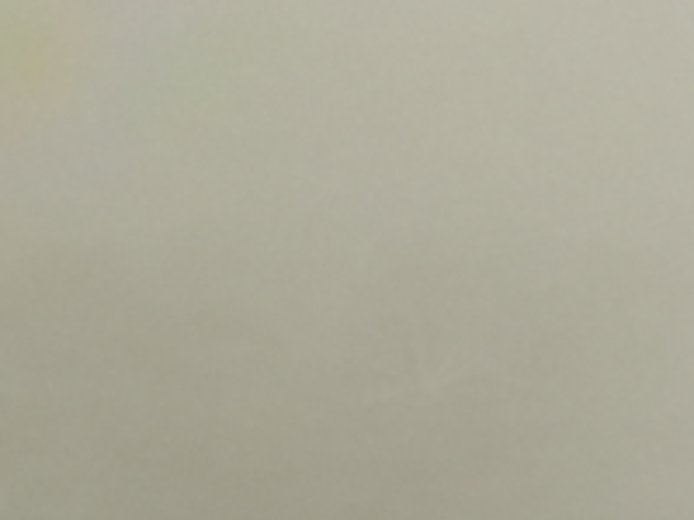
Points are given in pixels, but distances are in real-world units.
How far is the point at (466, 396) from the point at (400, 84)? 0.8 in.
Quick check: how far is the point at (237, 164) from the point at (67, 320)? 0.5 in.
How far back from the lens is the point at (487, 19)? 3.4 in.
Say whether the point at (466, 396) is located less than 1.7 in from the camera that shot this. No.
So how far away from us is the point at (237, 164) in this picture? 3.6 in.
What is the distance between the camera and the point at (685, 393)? 3.8 in.
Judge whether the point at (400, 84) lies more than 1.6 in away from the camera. Yes.
